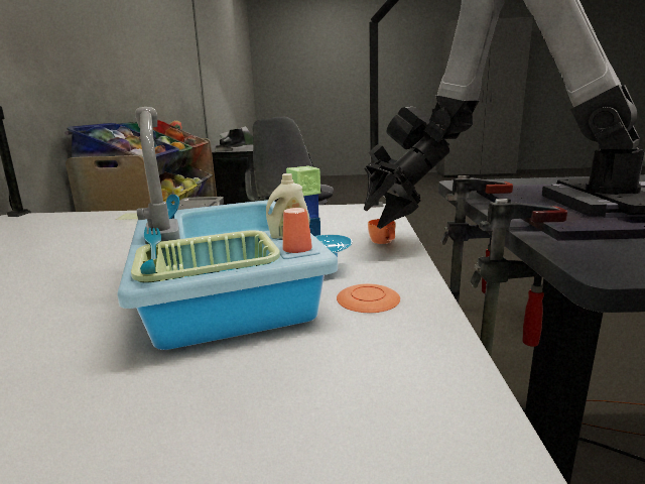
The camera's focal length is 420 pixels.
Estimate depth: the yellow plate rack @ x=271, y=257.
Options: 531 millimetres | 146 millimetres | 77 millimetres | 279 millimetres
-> 531 millimetres
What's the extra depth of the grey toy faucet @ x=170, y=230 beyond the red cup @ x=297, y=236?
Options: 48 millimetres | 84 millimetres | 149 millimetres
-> 84 millimetres
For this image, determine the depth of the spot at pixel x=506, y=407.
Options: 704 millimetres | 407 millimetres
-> 407 millimetres
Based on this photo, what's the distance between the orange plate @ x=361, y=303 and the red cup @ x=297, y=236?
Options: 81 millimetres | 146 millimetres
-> 146 millimetres
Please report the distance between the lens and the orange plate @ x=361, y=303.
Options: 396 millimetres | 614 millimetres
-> 614 millimetres
